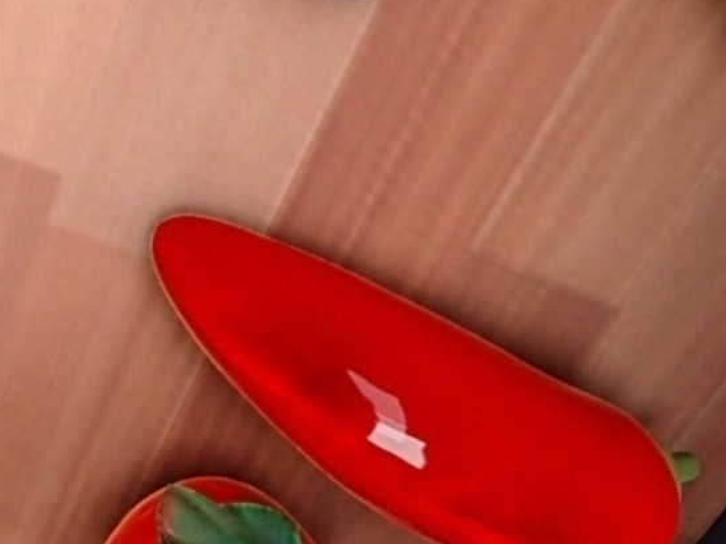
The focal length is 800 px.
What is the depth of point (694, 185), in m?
0.121
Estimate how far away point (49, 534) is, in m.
0.133
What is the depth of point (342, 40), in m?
0.103
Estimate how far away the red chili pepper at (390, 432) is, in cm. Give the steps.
Actual size ≈ 2.7 cm
Opposite edges: (357, 497), (447, 320)
Size in pixels = sqrt((447 - 357)^2 + (497 - 320)^2) = 199 px
Depth = focal length * actual size / size in pixels = 800 * 2.7 / 199 = 10.9 cm
